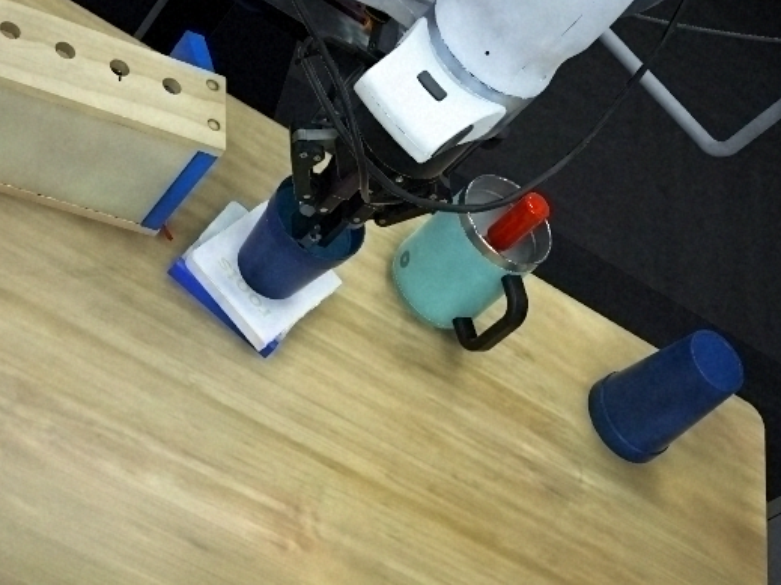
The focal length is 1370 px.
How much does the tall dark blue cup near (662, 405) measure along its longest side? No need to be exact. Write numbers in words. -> Fourteen centimetres.
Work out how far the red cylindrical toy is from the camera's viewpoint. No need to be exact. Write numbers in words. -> One hundred nine centimetres.
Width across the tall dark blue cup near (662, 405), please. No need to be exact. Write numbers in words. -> Seven centimetres.
